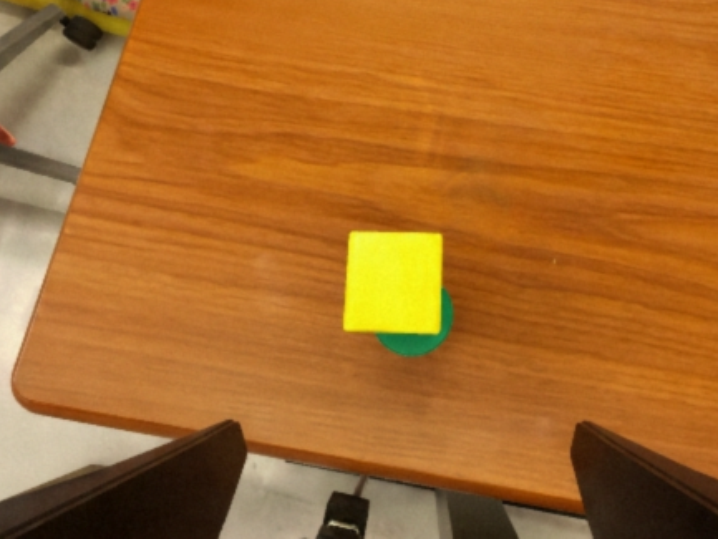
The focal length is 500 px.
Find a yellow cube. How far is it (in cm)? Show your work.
Position in the image: (373, 296)
Edges: (391, 333), (394, 232)
Apparent size = √((394 - 391)² + (333 - 232)²) = 101 px
Real size ≈ 3.0 cm
Distance = focal length × real size / apparent size = 500 × 3.0 / 101 = 14.9 cm
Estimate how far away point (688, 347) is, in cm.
23.4
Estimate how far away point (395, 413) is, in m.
0.227
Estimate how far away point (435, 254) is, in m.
0.153
